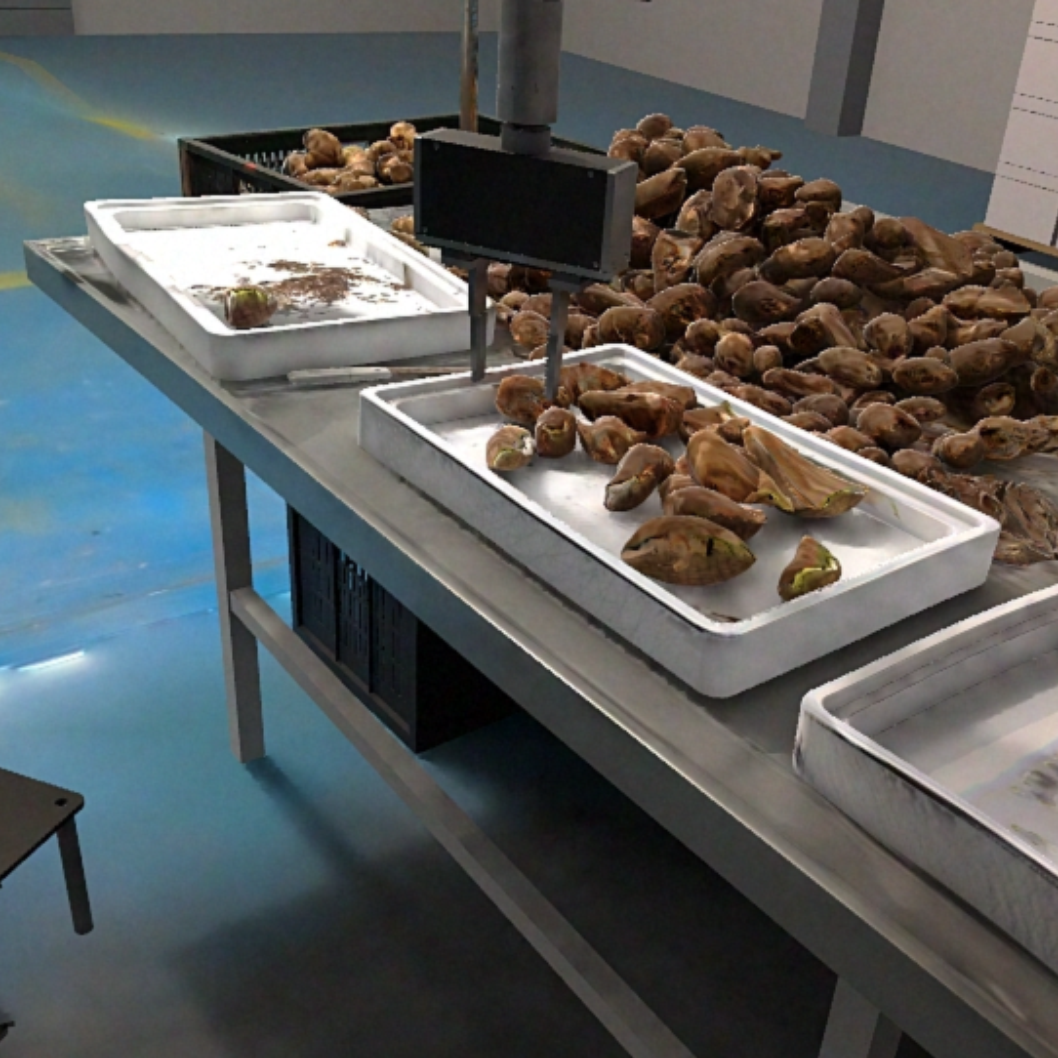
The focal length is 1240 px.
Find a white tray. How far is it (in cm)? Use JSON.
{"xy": [162, 260], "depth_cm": 140.5}
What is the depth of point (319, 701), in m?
1.556
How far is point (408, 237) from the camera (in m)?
1.522
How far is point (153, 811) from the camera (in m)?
1.767
